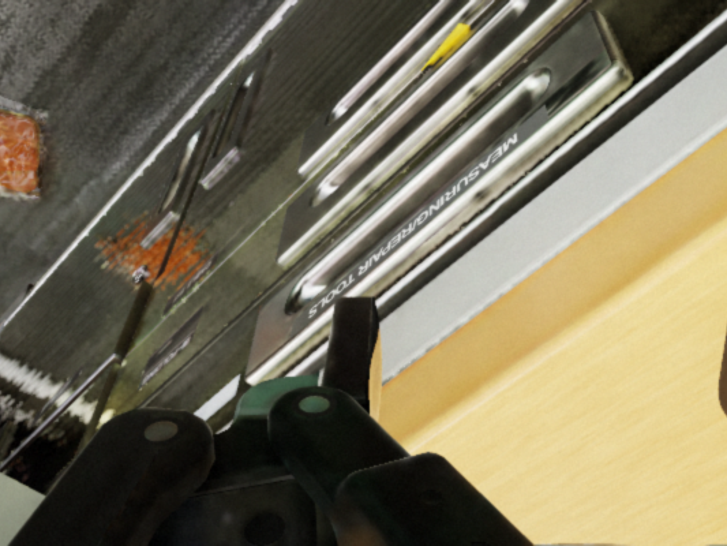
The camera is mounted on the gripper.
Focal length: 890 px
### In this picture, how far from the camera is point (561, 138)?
0.297m

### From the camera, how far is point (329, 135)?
0.513m

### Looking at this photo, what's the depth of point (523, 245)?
0.285m

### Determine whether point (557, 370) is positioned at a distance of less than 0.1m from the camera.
No

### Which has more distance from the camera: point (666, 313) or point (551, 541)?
Point (551, 541)

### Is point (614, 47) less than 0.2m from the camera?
No

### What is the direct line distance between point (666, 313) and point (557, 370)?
0.034m

